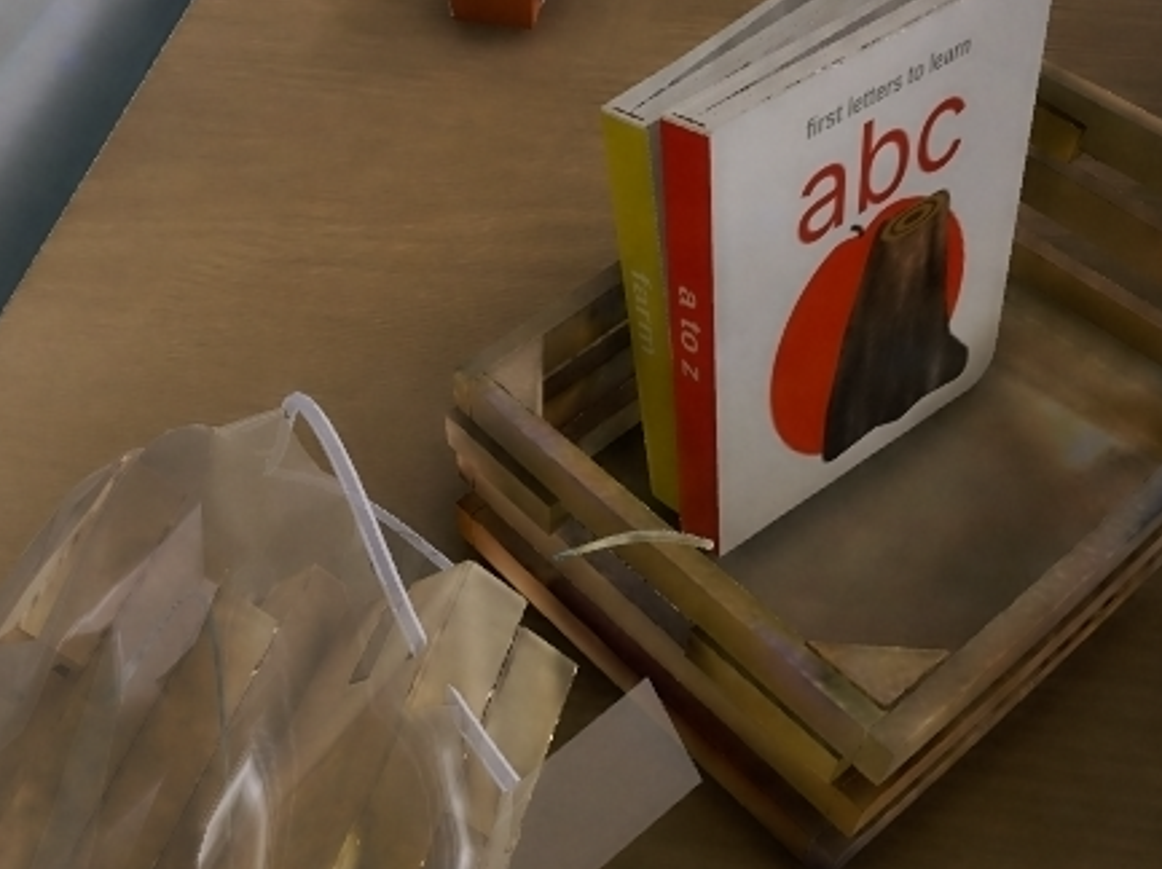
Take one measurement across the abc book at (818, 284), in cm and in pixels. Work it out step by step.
True span ≈ 10.5 cm
Opposite edges: (782, 514), (864, 5)
Apparent span = √((864 − 782)² + (514 − 5)²) = 516 px
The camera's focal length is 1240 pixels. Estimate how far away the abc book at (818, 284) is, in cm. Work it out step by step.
Depth = focal length × true span ÷ apparent span = 1240 × 10.5 ÷ 516 = 25.2 cm
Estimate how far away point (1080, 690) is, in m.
0.26
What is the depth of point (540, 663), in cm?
18.6
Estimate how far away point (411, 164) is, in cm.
37.5
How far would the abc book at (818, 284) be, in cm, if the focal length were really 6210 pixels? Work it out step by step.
Depth = focal length × true span ÷ apparent span = 6210 × 10.5 ÷ 516 = 126.4 cm
